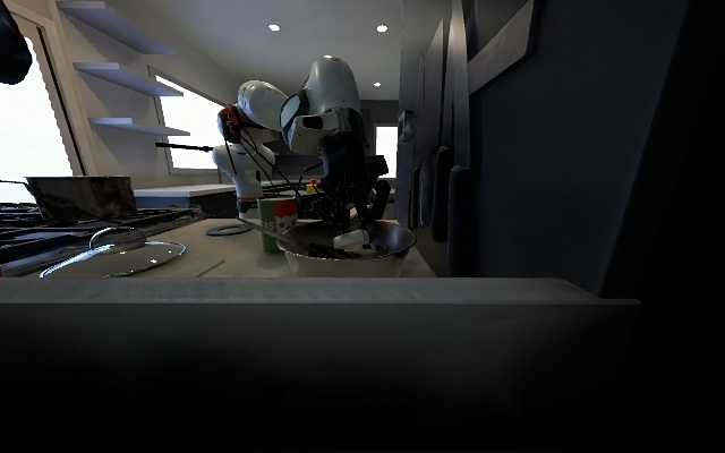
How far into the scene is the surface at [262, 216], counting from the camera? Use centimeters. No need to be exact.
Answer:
The surface at [262, 216] sits about 42 cm away.
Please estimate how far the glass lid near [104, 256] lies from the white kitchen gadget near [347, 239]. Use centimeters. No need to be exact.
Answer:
It comes to 41 cm.
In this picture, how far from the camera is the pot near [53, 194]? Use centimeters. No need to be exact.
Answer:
The pot near [53, 194] sits about 48 cm away.
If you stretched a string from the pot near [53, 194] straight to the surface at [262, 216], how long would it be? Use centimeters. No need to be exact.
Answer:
They're about 50 cm apart.
